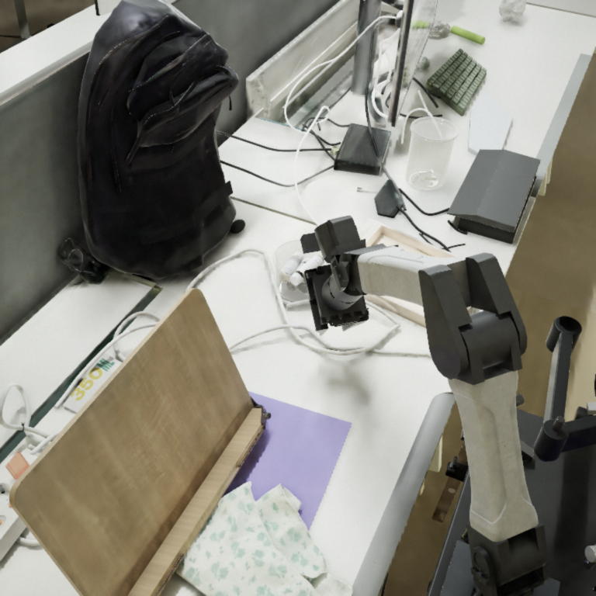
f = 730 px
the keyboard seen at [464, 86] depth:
2.08 m.
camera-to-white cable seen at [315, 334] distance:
1.33 m.
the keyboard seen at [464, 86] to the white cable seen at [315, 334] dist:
1.10 m.
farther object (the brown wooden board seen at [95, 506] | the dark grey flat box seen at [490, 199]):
The dark grey flat box.
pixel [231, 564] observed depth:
0.98 m.
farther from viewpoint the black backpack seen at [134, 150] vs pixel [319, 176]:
Pixel [319, 176].
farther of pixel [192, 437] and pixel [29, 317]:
Pixel [29, 317].
